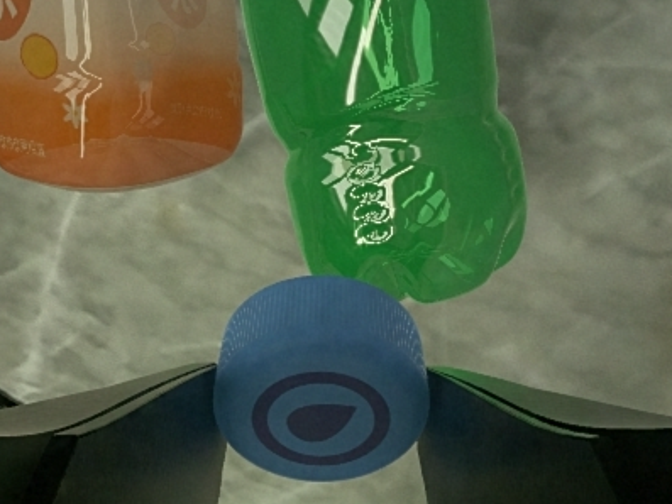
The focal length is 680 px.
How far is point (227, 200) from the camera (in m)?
0.223
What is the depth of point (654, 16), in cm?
18.9
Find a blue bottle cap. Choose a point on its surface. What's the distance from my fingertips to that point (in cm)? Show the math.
Where the fingertips would meet: pixel (322, 353), depth ≈ 10.9 cm
Blue bottle cap: pixel (313, 410), depth ≈ 9.9 cm
Ahead = object depth - fingertip depth = 9.9 - 10.9 = -1.0 cm
Right of the fingertips ≈ -0.1 cm
Down from the fingertips ≈ 0.7 cm
Total distance = √(ahead² + right² + down²) = √((-1.0)² + (-0.1)² + 0.7²) = 1.2 cm
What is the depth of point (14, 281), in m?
0.244
